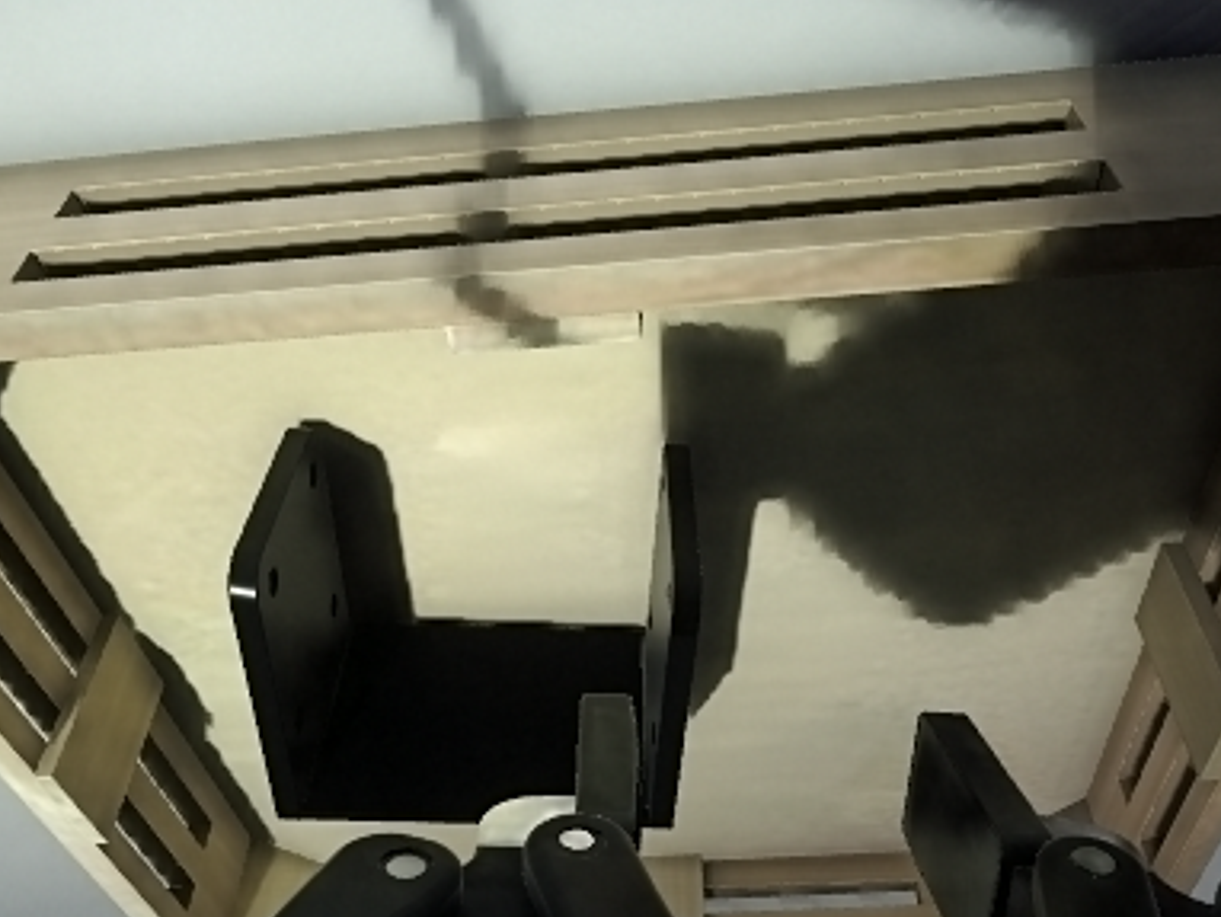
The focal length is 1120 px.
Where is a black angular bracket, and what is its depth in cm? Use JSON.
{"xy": [353, 752], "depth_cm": 26.2}
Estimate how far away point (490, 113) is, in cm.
20.2
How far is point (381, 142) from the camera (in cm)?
20.0
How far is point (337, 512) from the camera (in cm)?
27.2
